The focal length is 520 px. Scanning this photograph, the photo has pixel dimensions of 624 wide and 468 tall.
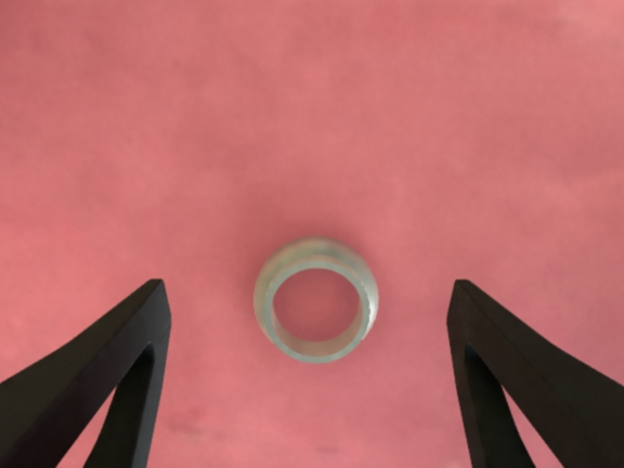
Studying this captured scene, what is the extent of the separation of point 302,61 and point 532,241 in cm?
8.9

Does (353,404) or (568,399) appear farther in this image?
(353,404)

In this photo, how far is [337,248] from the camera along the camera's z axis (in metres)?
0.154

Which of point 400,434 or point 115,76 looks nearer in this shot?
point 115,76

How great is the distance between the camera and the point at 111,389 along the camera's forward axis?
9.1cm

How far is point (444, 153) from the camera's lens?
0.159 meters

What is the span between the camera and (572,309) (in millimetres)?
168

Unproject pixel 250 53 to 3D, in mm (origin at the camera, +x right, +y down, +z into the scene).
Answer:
(-18, -53, 154)

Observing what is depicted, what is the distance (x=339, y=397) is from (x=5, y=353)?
0.109 meters

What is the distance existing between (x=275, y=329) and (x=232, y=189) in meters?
0.045

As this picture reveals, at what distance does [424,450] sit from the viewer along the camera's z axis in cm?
17.5

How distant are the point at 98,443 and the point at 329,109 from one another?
0.106 m

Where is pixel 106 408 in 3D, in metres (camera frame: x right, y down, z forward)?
(-0.067, 0.057, 0.171)

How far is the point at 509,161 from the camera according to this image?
0.160m

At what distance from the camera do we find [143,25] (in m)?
0.152

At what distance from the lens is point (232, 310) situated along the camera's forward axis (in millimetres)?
166

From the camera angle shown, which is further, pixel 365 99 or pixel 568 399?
pixel 365 99
